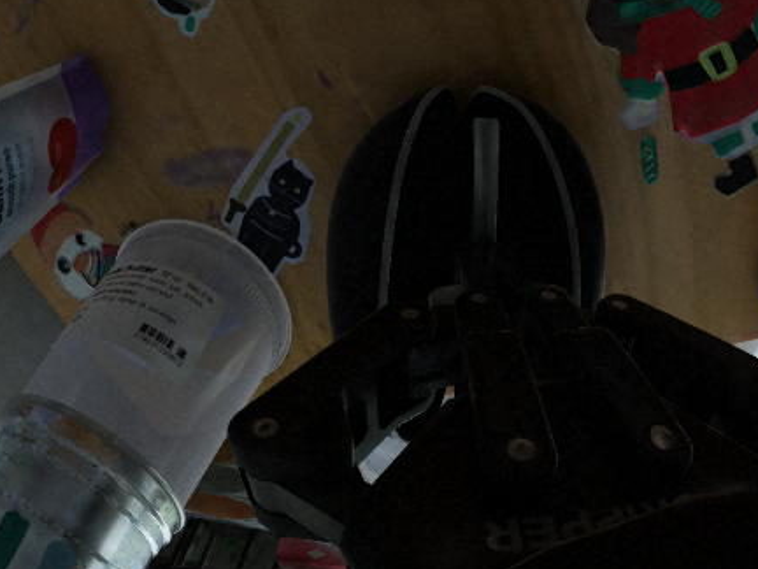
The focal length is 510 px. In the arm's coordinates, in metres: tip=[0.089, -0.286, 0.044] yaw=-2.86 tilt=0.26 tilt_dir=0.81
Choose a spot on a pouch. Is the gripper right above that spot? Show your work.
Pouch: at (16, 146)
Where the gripper would land: (483, 206)
Gap right in the picture ≈ -0.177 m
Gap up in the picture ≈ 0.056 m
Picture right, in the arm's axes = (cos(yaw), sin(yaw)) = (cos(-2.86), sin(-2.86)) = (-0.961, -0.278)
Picture up, in the arm's axes = (-sin(yaw), cos(yaw)) = (0.278, -0.961)
Move = gap right · picture right + gap up · picture up = -0.177 · (-0.961, -0.278) + 0.056 · (0.278, -0.961) = (0.186, -0.005) m
Target = tip + move = (0.089, -0.286) + (0.186, -0.005) = (0.275, -0.291) m
Length of the move = √(0.186² + (-0.005)²) = 0.186 m
Lined up (within 0.02 m)? 0.186 ≥ 0.02, so no
